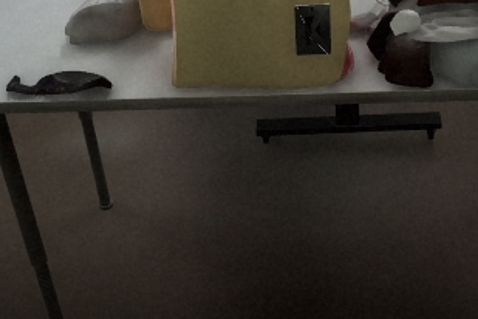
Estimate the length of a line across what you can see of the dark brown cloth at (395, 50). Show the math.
Actual size ≈ 17.0 cm
Edge pixels: (374, 31), (433, 84)
Apparent size = √((433 - 374)² + (84 - 31)²) = 79 px
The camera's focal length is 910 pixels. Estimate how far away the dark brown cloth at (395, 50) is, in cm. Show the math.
Distance = focal length · actual size / apparent size = 910 · 17.0 / 79 = 195.8 cm
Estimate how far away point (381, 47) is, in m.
1.936
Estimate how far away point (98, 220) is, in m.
2.995
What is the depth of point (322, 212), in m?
2.942
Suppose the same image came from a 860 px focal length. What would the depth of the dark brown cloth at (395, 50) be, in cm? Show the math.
Distance = focal length · actual size / apparent size = 860 · 17.0 / 79 = 185.1 cm
